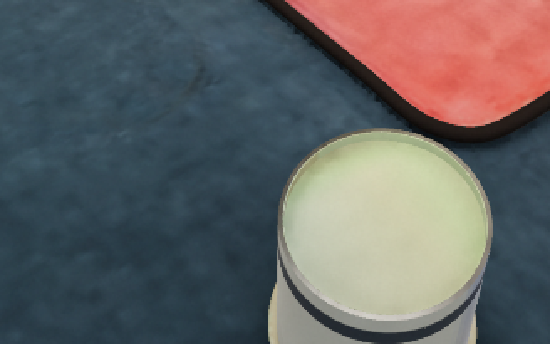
Report the depth value at the white paper cup at <396, 287>. 0.144 m
How much distance separates the camera from the pink cloth at <495, 20>? 0.292 m
What's the camera's distance to the surface at <381, 166>? 0.164 m
Distance of the surface at <342, 195> from the lens? 0.160 m
Does the surface at <507, 108> or the surface at <393, 160> sit farther from the camera? the surface at <507, 108>
From where this photo was taken, how far away is the surface at <517, 71>? 0.272 m
